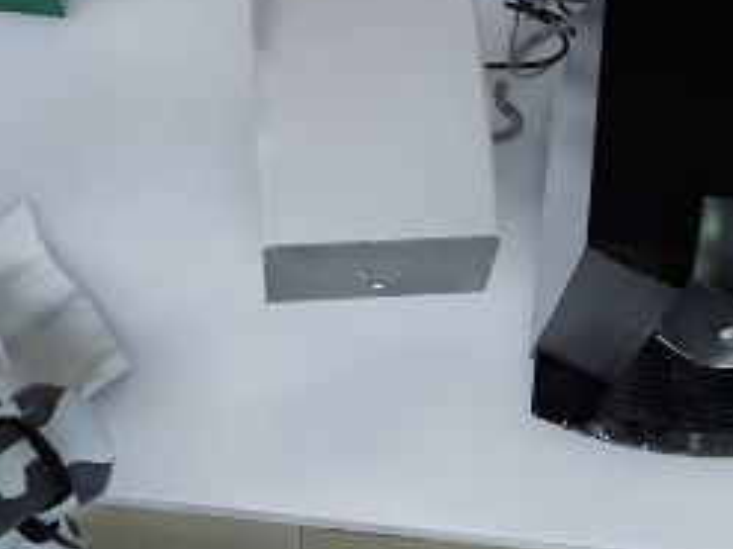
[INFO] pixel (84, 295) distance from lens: 144 cm
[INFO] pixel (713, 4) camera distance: 122 cm
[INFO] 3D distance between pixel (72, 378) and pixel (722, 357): 60 cm
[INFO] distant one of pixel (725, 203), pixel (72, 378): pixel (72, 378)
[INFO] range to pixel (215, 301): 145 cm
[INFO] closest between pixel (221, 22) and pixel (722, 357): pixel (722, 357)
